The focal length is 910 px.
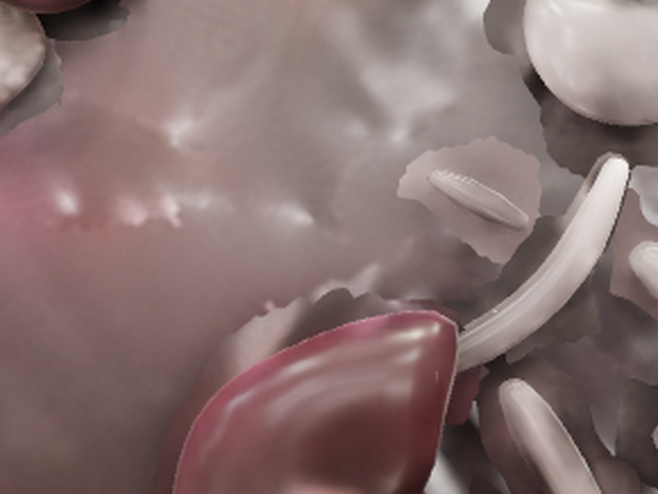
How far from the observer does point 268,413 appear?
157 mm

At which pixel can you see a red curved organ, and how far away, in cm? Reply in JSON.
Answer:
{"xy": [361, 399], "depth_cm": 15.6}

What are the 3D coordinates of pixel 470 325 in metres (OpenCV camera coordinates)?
(0.025, 0.014, 0.169)

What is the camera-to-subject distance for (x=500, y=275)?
17.1cm

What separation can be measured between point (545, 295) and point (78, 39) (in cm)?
9.8

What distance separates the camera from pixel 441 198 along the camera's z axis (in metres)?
0.171

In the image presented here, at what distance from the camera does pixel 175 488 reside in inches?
6.40

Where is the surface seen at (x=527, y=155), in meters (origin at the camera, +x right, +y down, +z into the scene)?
(0.037, -0.017, 0.172)

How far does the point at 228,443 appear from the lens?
0.518 feet

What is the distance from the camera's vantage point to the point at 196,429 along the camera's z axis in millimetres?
162

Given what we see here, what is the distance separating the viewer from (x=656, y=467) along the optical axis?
173 millimetres

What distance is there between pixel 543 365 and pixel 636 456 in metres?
0.022

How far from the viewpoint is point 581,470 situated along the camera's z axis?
0.546ft

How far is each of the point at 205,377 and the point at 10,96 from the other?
2.49 inches
